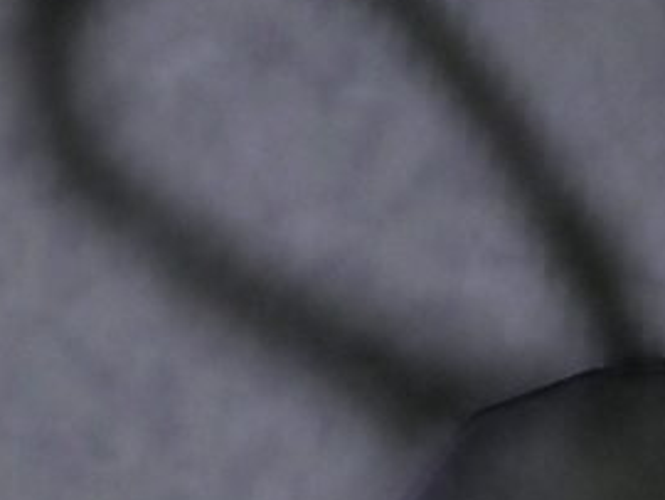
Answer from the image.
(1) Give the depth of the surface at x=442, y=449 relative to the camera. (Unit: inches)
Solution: 6.3
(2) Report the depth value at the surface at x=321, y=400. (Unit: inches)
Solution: 6.4
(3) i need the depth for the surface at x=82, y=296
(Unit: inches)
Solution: 6.4
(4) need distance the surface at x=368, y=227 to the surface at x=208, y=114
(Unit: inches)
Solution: 0.9
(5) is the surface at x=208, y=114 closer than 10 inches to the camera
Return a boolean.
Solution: true
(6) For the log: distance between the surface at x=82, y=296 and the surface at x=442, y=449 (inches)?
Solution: 1.8
